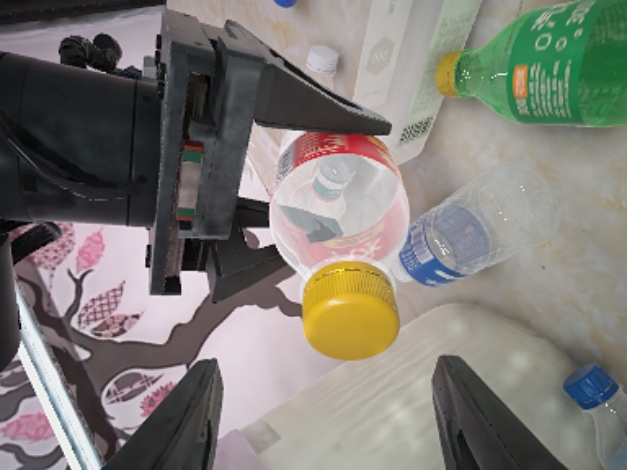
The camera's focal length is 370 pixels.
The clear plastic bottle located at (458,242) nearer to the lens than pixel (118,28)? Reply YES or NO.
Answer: YES
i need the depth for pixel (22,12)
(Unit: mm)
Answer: approx. 629 mm
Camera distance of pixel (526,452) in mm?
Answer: approx. 64 mm
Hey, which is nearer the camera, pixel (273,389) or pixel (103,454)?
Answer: pixel (103,454)
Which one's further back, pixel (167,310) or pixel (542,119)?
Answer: pixel (167,310)
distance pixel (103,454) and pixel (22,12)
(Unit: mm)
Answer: approx. 729 mm
